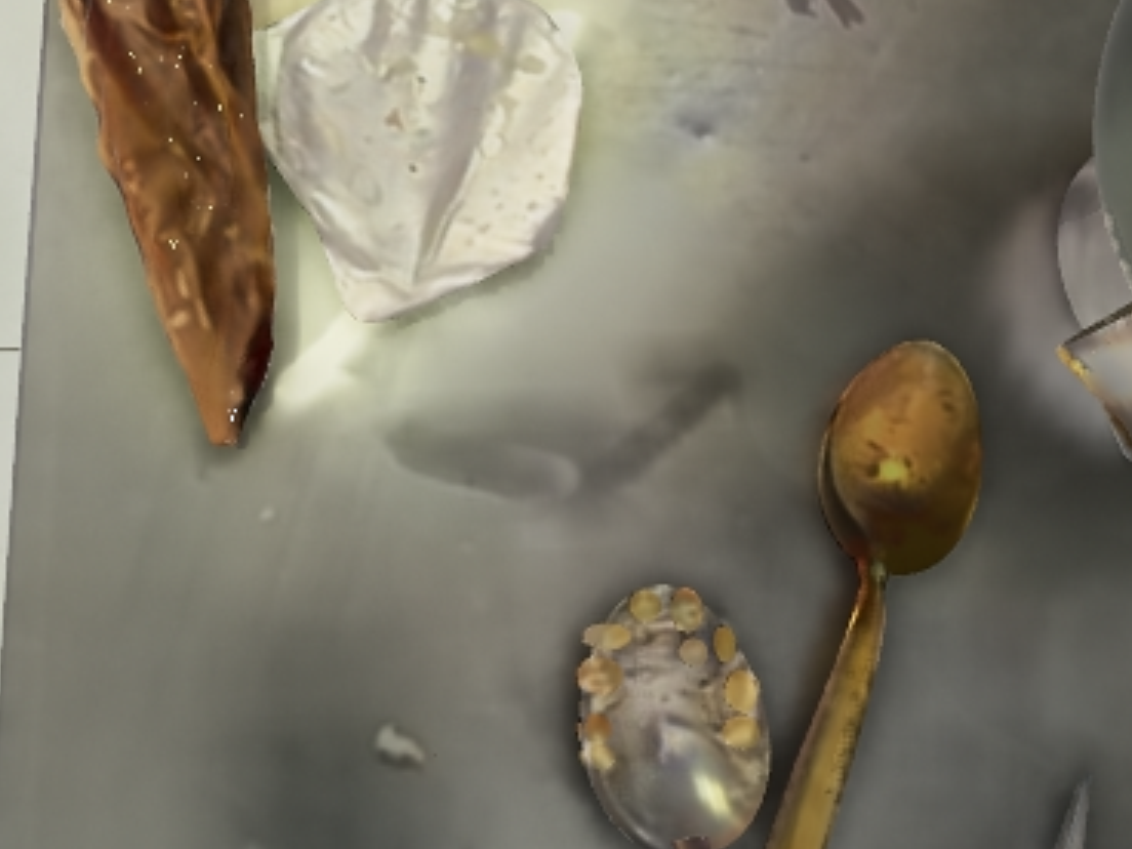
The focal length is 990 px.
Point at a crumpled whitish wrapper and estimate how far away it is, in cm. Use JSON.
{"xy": [459, 170], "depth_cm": 26.5}
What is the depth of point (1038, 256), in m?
0.301
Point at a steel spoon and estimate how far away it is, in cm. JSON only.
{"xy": [693, 779], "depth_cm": 24.2}
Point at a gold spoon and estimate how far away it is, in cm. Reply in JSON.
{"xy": [896, 484], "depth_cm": 27.3}
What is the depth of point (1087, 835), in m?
0.261
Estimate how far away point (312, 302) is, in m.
0.259
